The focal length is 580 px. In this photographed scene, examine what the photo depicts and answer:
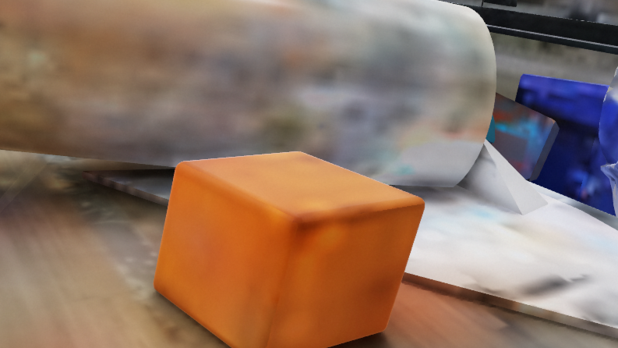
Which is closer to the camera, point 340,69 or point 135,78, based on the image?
point 135,78

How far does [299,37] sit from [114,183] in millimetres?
123

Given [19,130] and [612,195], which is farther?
[612,195]

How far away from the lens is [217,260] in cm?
19.1

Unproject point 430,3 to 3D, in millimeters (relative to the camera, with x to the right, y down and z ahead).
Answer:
(69, -97, 338)

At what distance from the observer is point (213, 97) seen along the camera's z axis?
27.2cm

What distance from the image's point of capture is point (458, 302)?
0.780ft

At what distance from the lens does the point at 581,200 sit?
3.021ft

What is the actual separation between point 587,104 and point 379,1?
2.289 ft

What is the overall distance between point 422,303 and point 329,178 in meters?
0.069

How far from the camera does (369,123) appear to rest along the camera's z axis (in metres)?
0.303

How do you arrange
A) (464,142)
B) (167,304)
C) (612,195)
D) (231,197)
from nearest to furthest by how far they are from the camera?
(231,197)
(167,304)
(464,142)
(612,195)

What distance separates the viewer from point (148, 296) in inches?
8.41

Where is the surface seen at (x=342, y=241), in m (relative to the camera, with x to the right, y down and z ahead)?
(0.010, 0.021, 0.181)

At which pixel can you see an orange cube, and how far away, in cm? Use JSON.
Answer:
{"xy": [292, 256], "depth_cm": 17.3}

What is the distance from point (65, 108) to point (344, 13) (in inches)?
5.65

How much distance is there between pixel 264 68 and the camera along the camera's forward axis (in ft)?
0.908

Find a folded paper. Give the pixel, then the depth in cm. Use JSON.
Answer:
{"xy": [496, 182], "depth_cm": 33.3}

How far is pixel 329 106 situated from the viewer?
11.51 inches
